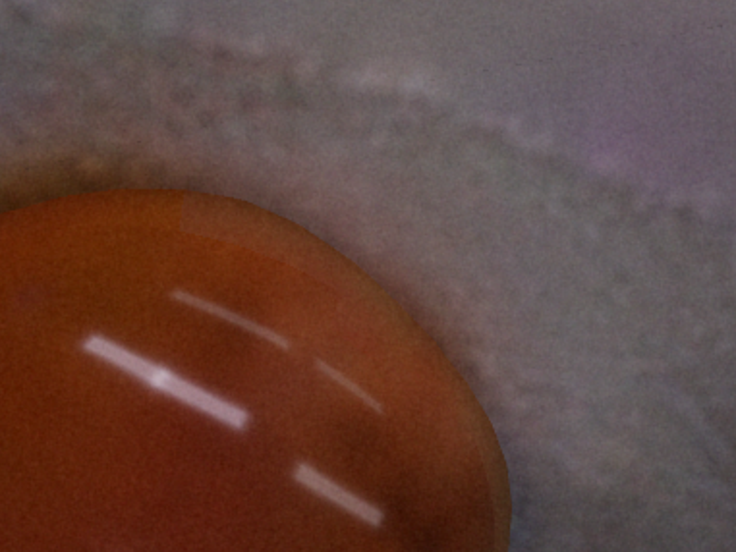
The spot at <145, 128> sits 0.07m from the camera.
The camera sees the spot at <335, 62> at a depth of 0.07m.
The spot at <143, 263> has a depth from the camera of 0.07m.
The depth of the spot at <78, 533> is 0.07m.
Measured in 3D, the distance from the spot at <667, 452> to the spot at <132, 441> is 0.03m.
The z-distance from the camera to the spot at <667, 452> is 0.08m.
